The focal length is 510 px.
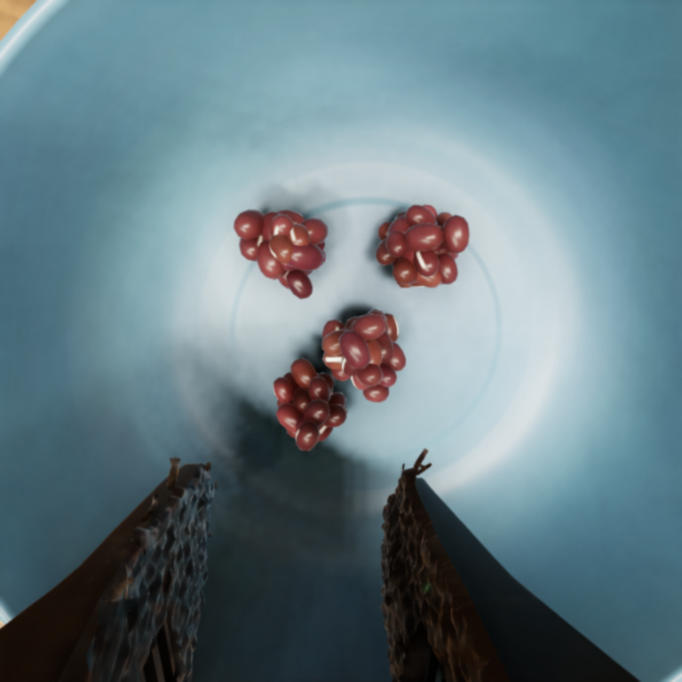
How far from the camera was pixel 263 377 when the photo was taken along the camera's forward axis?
15.2 centimetres

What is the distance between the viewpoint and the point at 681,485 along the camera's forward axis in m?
0.119

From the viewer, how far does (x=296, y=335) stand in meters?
0.149

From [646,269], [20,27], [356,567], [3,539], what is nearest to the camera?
[20,27]

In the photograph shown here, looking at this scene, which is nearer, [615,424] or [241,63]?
[241,63]

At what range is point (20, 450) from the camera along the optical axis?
0.106 meters

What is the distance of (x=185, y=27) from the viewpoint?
8.9cm

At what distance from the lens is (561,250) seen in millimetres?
142

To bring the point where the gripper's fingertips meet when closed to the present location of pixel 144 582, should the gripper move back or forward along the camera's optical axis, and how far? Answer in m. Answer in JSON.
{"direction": "back", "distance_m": 0.039}

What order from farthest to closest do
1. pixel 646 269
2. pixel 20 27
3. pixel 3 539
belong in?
1. pixel 646 269
2. pixel 3 539
3. pixel 20 27

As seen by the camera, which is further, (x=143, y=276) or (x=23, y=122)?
(x=143, y=276)

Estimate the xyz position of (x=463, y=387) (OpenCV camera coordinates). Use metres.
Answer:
(0.038, 0.014, 0.154)

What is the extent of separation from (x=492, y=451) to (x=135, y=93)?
0.135m

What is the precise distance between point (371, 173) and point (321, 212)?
17mm

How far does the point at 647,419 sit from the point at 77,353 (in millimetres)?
145

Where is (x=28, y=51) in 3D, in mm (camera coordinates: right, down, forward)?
(-46, -43, 74)

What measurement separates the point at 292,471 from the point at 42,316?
0.084 meters

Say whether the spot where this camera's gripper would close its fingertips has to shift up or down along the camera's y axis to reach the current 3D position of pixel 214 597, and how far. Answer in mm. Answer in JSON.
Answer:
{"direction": "down", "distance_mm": 37}

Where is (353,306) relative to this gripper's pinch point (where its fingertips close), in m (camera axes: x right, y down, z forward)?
(0.012, -0.040, 0.050)

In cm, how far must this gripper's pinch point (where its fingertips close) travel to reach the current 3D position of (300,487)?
6.5

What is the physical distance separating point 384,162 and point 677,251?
0.244 ft

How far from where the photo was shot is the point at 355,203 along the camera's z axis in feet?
0.461

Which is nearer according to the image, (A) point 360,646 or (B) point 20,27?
(B) point 20,27

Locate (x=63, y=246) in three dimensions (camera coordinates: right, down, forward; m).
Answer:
(-0.060, -0.020, 0.109)

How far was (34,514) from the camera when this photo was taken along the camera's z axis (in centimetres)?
10.6

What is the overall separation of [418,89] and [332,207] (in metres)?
0.037

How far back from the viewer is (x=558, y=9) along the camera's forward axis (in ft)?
0.295
